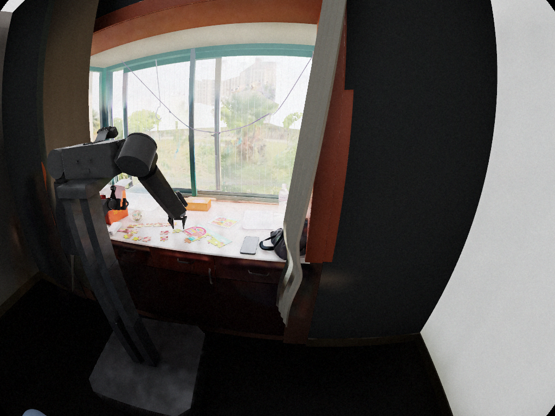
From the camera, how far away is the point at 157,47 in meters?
1.261

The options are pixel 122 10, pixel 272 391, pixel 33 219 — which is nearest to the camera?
pixel 122 10

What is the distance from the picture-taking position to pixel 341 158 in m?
0.953

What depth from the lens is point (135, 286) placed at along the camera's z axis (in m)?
1.365

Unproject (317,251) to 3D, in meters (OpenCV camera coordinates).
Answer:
(0.195, 0.208, 1.110)

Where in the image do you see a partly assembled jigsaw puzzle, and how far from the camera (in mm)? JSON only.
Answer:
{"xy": [193, 231], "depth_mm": 1372}

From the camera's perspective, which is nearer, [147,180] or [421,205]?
[147,180]

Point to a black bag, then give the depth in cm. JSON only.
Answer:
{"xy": [278, 236], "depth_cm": 125.7}

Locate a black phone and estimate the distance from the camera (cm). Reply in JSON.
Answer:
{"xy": [249, 246], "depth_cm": 123.7}

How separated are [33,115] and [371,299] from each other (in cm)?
260.8

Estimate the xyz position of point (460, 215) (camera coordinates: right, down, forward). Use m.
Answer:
(0.996, 0.040, 1.001)

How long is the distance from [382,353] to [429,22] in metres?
1.983

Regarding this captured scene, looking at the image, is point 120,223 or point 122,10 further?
point 120,223

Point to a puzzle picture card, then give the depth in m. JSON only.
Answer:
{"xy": [219, 220], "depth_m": 1.536}

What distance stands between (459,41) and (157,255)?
198.5 cm

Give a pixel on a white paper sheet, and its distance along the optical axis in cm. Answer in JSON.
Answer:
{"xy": [255, 219], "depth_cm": 157.3}

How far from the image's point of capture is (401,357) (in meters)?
1.261

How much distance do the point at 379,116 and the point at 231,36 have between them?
1083mm

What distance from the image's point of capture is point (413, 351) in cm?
128.6

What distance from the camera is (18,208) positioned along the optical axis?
1245 millimetres

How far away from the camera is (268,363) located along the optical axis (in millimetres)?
1278

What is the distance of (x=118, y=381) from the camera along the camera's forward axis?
77.5 centimetres
